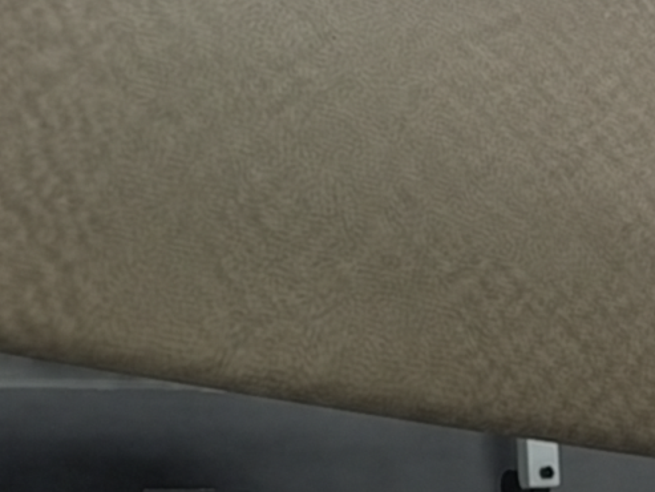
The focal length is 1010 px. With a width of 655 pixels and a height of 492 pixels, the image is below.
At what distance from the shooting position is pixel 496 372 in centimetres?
30.1

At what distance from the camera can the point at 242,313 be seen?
274 mm

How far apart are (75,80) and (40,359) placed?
0.260 ft

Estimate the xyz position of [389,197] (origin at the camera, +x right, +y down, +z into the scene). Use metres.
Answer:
(0.019, -0.015, 0.311)

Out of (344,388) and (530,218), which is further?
(530,218)

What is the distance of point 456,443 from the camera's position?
1.207 meters

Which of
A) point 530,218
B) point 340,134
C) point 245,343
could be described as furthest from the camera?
point 530,218

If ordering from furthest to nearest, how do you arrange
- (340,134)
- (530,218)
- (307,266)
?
(530,218)
(340,134)
(307,266)

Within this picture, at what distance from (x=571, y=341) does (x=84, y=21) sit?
0.178 m

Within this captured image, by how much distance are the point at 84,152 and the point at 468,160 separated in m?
0.124

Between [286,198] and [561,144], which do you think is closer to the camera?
[286,198]

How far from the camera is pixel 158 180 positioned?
282 millimetres

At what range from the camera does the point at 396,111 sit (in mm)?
322

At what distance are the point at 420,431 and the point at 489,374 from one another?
0.913m

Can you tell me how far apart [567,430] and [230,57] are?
153mm

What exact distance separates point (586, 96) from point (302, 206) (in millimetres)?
124

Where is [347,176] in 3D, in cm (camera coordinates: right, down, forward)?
(0.6, -2.1, 30.7)

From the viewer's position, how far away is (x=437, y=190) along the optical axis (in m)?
0.319

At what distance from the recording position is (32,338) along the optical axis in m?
0.250

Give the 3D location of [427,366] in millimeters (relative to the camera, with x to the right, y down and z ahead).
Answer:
(29, 35, 292)

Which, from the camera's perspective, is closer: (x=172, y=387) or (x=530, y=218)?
(x=172, y=387)

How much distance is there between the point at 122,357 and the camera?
25.8 centimetres

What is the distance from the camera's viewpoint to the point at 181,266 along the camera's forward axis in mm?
274
